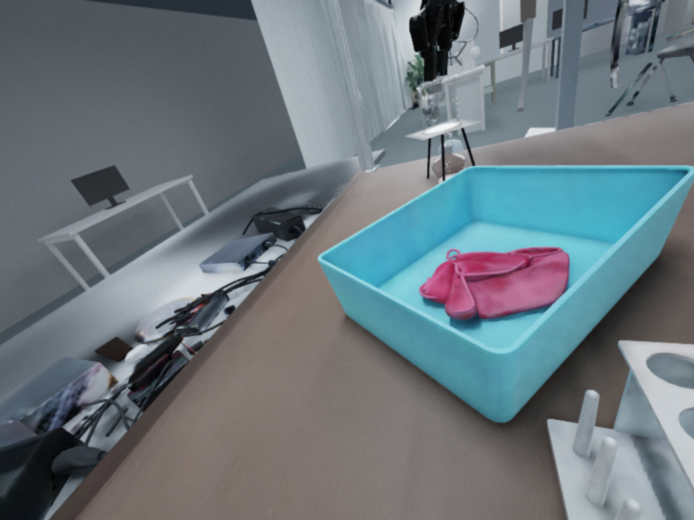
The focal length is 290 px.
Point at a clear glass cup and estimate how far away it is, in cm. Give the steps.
Position in the image: (433, 95)
Edge pixels: (436, 83), (444, 130)
Span in the image = √((444 − 436)² + (130 − 83)²) = 48 px
Actual span ≈ 9.7 cm
Distance = focal length × actual span ÷ span in the image = 290 × 9.7 ÷ 48 = 58.6 cm
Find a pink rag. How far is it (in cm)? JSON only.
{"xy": [502, 280], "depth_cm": 34.0}
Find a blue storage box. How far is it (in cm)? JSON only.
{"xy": [509, 201], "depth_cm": 44.5}
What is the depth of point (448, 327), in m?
0.21
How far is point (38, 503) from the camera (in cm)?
31.1
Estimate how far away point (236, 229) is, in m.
1.02
